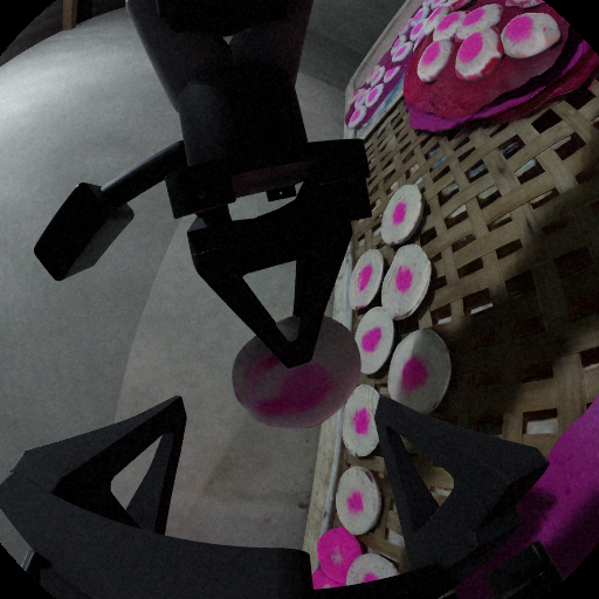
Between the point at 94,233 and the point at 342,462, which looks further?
the point at 342,462

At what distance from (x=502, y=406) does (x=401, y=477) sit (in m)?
0.115

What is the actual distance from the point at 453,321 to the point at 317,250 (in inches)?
6.61

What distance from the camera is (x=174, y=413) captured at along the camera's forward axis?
95 millimetres

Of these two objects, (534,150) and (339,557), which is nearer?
(534,150)

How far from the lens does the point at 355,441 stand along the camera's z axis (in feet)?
0.888

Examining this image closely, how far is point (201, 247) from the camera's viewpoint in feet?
0.306

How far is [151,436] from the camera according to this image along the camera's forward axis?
0.239 ft

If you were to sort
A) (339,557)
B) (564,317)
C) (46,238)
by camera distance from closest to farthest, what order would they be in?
1. (46,238)
2. (564,317)
3. (339,557)

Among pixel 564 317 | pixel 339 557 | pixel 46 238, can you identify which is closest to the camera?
pixel 46 238

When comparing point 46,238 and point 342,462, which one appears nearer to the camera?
point 46,238

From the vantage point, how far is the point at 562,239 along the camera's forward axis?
11.7 cm

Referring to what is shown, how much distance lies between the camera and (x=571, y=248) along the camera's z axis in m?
0.109

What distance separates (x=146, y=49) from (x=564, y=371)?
0.276 metres

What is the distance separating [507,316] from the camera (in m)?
0.155

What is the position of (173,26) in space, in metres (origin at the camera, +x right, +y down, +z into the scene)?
(-0.049, -0.106, 0.055)

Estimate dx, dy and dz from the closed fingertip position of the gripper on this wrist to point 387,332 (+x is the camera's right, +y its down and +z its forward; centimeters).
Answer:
(10.4, -1.3, 16.7)

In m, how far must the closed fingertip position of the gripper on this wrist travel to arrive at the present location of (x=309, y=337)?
0.041

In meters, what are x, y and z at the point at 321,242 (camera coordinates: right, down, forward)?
(0.009, -0.023, 0.106)

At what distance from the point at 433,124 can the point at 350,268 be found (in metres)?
0.253

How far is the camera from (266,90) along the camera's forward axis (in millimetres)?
80

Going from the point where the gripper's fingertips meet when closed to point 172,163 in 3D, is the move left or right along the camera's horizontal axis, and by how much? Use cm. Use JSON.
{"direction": "left", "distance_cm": 4.7}

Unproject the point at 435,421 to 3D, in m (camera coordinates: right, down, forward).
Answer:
(0.046, 0.041, 0.075)

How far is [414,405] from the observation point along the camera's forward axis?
0.686ft

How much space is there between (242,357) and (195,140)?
110mm

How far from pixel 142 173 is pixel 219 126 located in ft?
0.137

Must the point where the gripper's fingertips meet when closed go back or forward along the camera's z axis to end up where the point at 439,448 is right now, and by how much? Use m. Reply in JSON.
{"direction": "back", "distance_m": 0.048}
